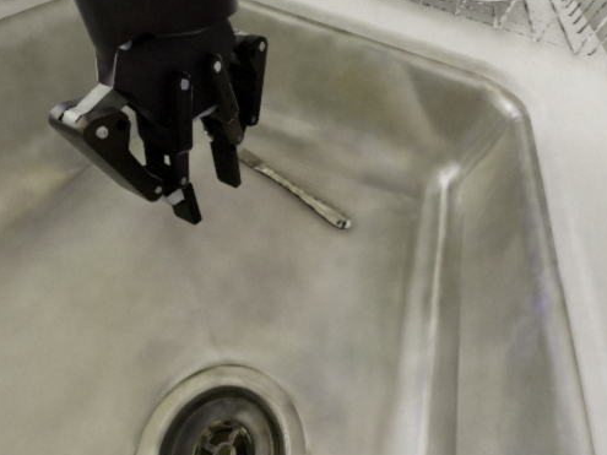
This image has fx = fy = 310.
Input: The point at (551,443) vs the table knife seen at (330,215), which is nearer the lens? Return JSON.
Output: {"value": "point at (551,443)"}
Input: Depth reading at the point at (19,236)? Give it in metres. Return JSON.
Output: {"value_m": 0.263}
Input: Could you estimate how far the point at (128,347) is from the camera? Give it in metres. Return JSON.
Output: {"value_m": 0.235}
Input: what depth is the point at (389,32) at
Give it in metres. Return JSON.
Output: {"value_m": 0.320}
